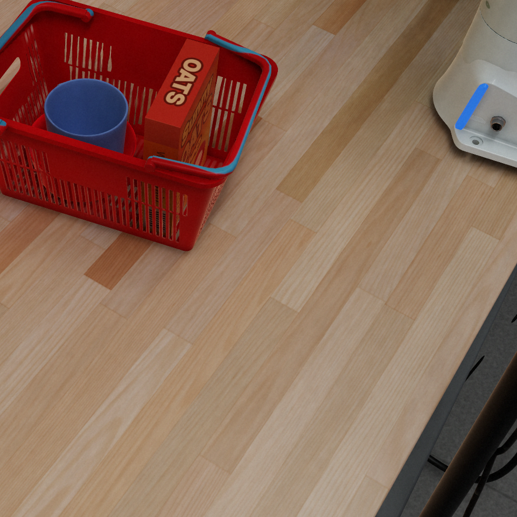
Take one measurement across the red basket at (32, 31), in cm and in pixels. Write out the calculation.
Real size ≈ 22.8 cm
Edges: (71, 215), (132, 17)
Apparent size = √((132 - 71)² + (215 - 17)²) = 207 px
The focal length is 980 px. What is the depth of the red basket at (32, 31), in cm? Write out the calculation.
Distance from the camera = focal length · real size / apparent size = 980 · 22.8 / 207 = 107.9 cm
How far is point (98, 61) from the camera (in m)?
1.12
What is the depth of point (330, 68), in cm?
127.9
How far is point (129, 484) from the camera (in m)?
0.90
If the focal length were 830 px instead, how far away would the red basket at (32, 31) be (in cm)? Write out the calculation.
Distance from the camera = focal length · real size / apparent size = 830 · 22.8 / 207 = 91.4 cm
